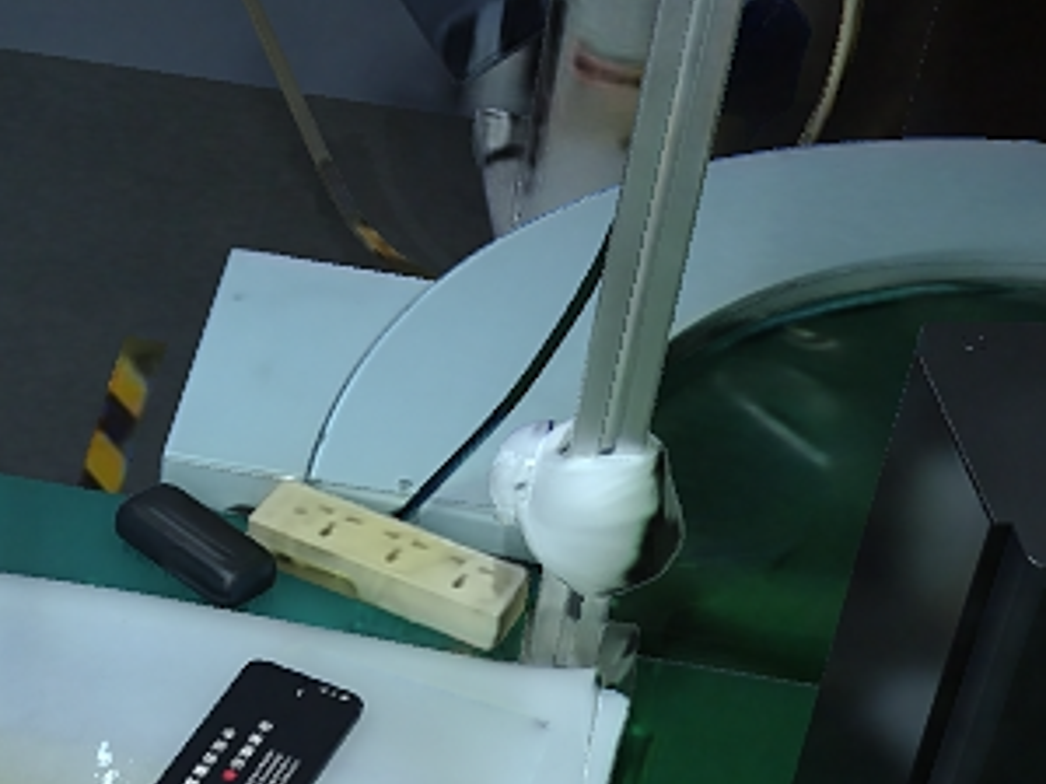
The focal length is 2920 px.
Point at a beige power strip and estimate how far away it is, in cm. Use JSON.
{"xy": [477, 589], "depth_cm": 175.2}
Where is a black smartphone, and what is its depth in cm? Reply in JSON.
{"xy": [222, 775], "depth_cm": 163.2}
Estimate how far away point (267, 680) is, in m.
1.696
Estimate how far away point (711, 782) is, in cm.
171.5
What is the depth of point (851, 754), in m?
1.526
